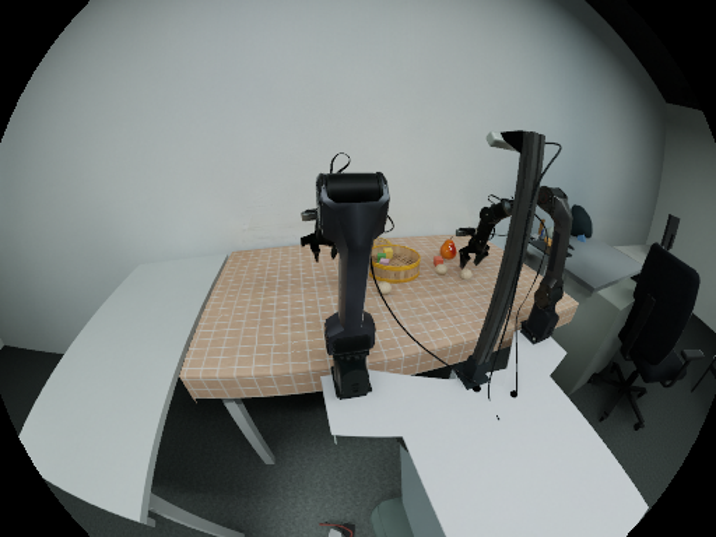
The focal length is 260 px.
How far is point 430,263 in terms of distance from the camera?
3.640 feet

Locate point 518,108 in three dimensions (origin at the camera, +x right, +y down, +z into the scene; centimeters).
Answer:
(97.8, -97.8, 117.4)

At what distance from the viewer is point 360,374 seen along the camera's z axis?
484mm

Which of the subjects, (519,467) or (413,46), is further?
(413,46)

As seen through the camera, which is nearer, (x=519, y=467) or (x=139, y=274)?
(x=519, y=467)

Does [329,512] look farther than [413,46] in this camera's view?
No

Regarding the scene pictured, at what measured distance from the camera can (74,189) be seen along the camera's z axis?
79.2cm

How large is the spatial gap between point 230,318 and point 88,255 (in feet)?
4.154

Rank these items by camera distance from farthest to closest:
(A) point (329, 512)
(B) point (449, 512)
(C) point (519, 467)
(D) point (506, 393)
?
(A) point (329, 512), (D) point (506, 393), (C) point (519, 467), (B) point (449, 512)

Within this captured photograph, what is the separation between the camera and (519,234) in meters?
0.384

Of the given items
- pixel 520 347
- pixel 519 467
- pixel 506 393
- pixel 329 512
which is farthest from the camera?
pixel 329 512

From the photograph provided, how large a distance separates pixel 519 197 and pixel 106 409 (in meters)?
1.034

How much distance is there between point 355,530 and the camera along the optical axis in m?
0.667

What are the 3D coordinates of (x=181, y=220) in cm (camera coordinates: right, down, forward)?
(-88.3, -24.1, 108.2)

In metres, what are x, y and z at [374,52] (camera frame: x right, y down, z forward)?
(0.075, -1.009, 0.927)

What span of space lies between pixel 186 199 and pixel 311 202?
62.7 centimetres

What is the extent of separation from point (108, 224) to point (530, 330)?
1978 millimetres

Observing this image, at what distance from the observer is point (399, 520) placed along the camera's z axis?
630mm

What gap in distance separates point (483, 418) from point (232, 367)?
0.608m

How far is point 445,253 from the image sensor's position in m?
1.121

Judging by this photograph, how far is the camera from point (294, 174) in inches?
44.49

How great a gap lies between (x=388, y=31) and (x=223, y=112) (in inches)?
34.10

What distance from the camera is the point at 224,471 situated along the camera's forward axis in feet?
2.770
